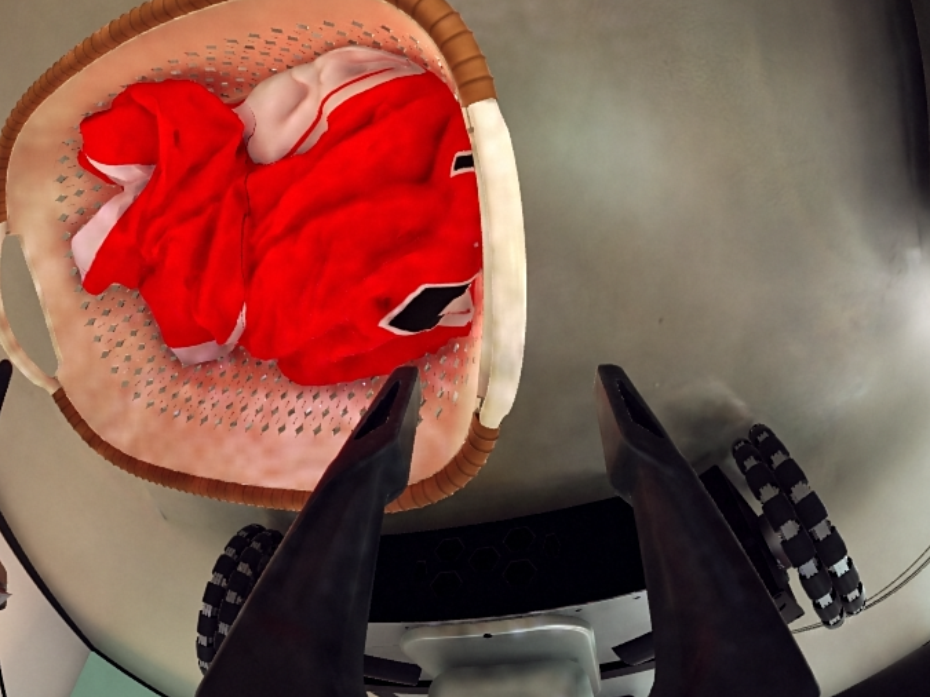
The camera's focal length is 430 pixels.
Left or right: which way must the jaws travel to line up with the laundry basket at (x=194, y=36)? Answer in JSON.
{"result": "left"}

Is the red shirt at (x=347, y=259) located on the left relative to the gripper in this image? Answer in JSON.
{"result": true}

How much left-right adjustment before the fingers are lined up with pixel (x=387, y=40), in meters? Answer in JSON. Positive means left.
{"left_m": 0.054}

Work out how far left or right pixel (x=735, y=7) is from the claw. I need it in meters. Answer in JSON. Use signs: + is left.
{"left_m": -0.159}

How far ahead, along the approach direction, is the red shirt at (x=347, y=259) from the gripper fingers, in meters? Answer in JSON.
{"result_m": 0.115}

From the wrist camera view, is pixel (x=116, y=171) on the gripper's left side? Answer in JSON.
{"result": true}

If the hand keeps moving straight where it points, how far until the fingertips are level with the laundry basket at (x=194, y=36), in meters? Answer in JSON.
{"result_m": 0.090}

